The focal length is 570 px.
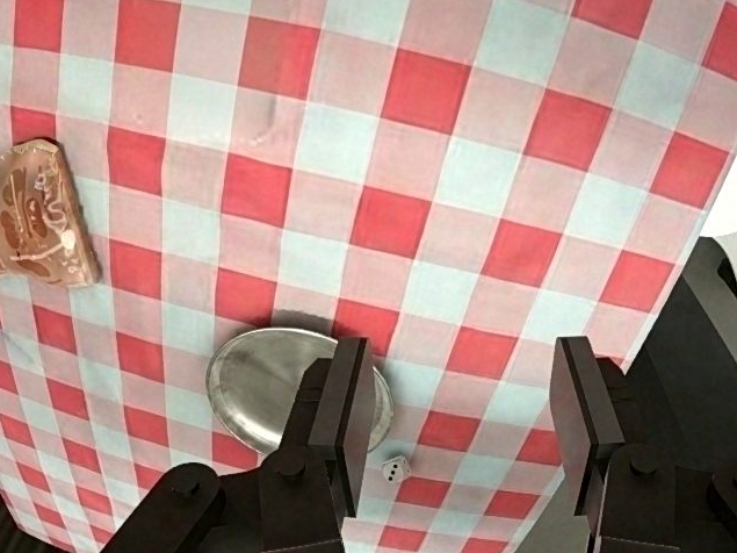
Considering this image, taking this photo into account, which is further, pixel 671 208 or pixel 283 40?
pixel 671 208

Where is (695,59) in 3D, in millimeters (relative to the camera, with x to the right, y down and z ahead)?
(176, -120, 260)

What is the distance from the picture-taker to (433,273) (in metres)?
0.350

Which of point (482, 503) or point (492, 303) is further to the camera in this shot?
point (482, 503)

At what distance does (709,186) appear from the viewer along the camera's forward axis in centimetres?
29.6

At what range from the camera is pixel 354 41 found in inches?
11.11

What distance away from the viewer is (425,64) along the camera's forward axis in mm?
284

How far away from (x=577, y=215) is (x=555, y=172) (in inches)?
1.23

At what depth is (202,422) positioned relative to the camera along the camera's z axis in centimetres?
44.8

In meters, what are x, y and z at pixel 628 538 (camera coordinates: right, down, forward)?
(0.038, 0.040, 0.074)

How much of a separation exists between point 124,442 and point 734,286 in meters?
1.126

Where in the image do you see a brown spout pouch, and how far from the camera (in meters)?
[20, 225], 0.344 meters

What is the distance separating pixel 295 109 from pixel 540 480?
0.350m

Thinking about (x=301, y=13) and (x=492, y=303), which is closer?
(x=301, y=13)

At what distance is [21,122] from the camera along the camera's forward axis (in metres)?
0.326

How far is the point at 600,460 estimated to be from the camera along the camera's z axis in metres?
0.095

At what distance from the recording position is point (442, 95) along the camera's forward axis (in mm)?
292

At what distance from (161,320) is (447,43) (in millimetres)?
270
